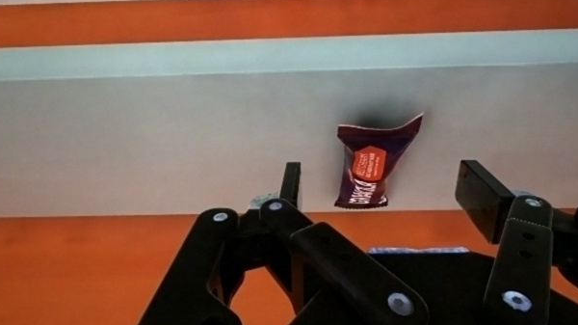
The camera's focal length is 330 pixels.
Relative to the camera, the snack bar at <374, 163> sits at a depth of twenty-one centimetres.
Relative to the camera, pixel <180, 312> sits at a depth of eight centimetres.
Relative to the camera, pixel <74, 287> sits at a depth of thirty-three centimetres.
Relative to the camera, pixel <511, 154> sits at a depth of twenty-four centimetres.
Relative to the camera, pixel <459, 134> sits at a depth of twenty-two centimetres.
Relative to the camera, pixel <489, 113> sits at a depth of twenty centimetres.
